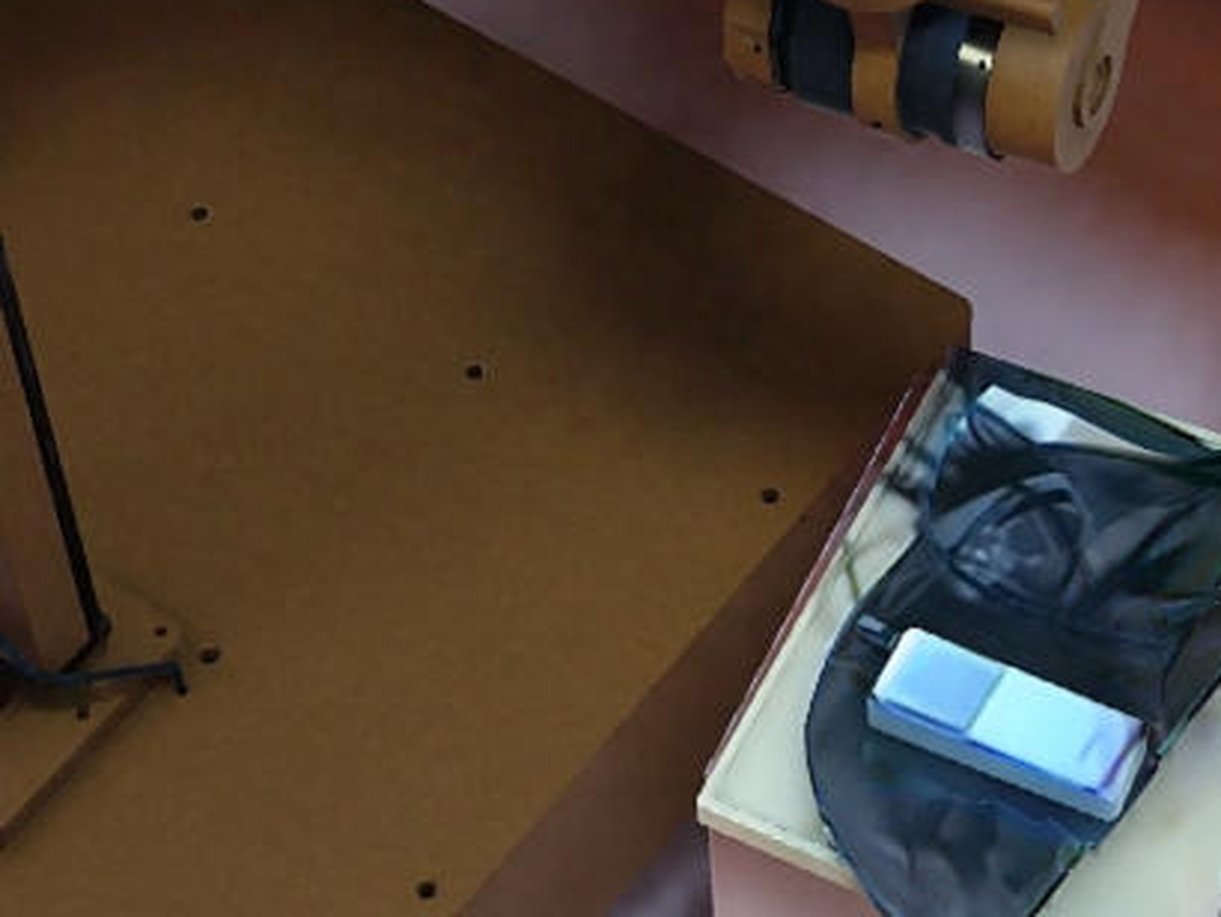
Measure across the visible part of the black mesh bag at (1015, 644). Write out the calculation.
Real size ≈ 16.8 cm
Edges: (899, 559), (1164, 753)
Size in pixels = √((1164 − 899)² + (753 − 559)²) = 328 px
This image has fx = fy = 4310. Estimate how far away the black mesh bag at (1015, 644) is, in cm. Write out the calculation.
Depth = focal length × real size ÷ size in pixels = 4310 × 16.8 ÷ 328 = 220.8 cm
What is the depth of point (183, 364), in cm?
227.6
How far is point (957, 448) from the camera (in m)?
2.173
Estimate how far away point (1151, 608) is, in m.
2.095
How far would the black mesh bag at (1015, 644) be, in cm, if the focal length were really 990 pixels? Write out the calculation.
Depth = focal length × real size ÷ size in pixels = 990 × 16.8 ÷ 328 = 50.7 cm
